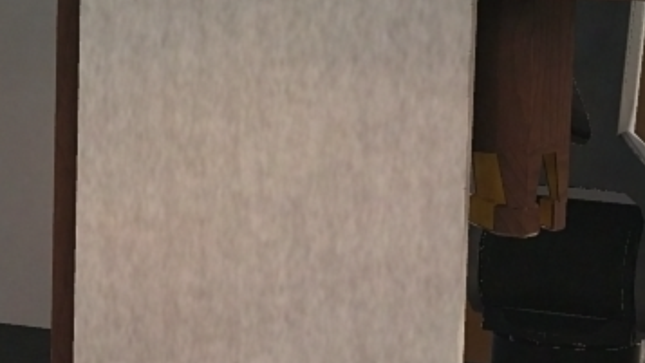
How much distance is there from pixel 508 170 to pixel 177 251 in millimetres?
104

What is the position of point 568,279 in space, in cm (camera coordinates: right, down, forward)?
(11.6, 4.6, 127.0)

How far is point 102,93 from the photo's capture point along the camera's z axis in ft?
2.56

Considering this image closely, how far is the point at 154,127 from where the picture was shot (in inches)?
30.35

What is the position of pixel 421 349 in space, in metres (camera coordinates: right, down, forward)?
(0.027, 0.046, 0.731)

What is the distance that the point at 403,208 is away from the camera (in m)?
0.73

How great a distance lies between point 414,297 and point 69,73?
0.14m

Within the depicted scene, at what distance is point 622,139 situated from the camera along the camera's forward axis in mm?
1273

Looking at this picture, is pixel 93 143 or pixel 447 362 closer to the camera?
pixel 447 362

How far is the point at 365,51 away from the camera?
2.405ft

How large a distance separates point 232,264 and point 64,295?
0.223ft

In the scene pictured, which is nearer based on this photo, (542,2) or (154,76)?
(542,2)

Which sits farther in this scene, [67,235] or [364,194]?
[67,235]

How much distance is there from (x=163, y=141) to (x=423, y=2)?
94 mm

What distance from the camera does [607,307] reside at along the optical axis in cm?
126.9

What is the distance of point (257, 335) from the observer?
0.76 metres

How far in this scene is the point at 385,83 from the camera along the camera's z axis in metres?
0.73

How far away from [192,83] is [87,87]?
0.120 feet

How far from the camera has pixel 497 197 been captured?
28.93 inches

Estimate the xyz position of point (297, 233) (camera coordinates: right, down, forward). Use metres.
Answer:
(-0.007, 0.015, 0.749)

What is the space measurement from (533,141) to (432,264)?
43mm
